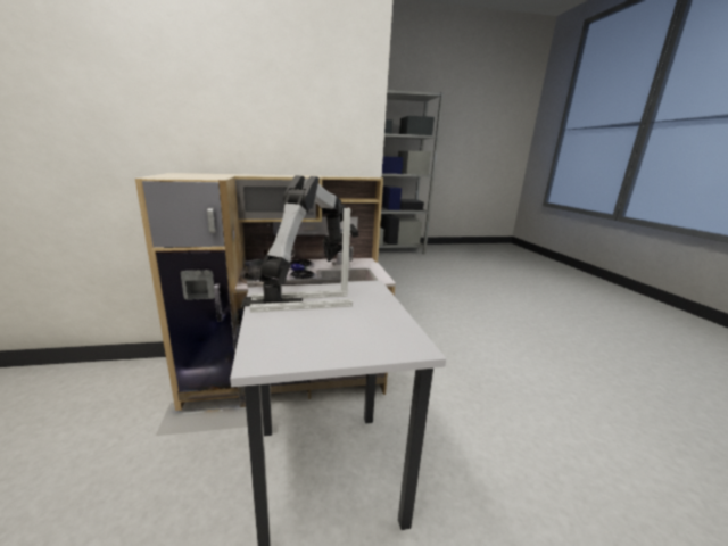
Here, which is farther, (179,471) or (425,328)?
(425,328)

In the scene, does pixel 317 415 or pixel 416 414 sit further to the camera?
pixel 317 415

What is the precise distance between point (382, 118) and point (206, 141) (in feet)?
2.855

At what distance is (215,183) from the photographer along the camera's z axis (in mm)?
1167

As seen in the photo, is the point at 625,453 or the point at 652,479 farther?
the point at 625,453

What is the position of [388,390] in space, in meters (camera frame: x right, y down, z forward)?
(0.115, 0.598, 1.695)

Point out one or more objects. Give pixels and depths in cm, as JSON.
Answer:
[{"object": "dark navy fridge door", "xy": [199, 280], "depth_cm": 131.9}, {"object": "freezer door", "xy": [180, 214], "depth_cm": 117.3}]

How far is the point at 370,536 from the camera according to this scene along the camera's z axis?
1.038 metres

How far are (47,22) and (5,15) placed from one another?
146mm

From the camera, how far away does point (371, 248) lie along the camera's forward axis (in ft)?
5.874

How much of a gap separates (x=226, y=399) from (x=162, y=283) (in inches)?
25.86

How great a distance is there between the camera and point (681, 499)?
4.135 ft

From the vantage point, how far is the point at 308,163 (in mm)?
1667

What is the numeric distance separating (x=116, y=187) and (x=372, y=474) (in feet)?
5.578

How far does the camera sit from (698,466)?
1.405 m

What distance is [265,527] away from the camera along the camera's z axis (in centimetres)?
91.8

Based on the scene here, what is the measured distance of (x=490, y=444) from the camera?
56.10 inches

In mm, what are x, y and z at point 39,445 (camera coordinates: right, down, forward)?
(-1297, 686, 1226)
